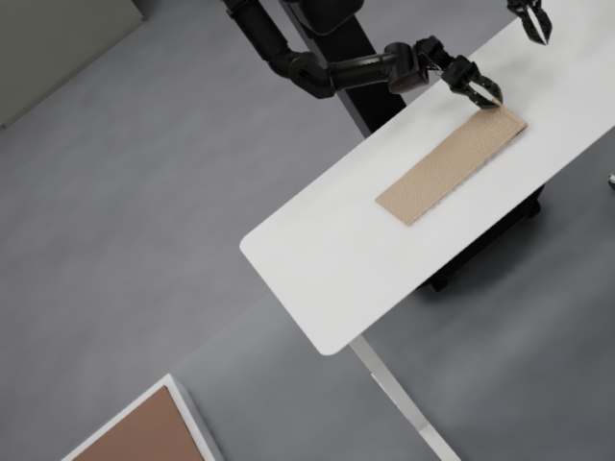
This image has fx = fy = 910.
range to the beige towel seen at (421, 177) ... 228 cm
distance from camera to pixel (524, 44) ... 246 cm
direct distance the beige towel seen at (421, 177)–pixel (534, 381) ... 80 cm
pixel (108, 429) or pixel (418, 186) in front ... pixel (418, 186)
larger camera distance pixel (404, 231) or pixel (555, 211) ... pixel (555, 211)
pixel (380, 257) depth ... 217 cm
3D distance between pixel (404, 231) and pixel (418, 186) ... 14 cm
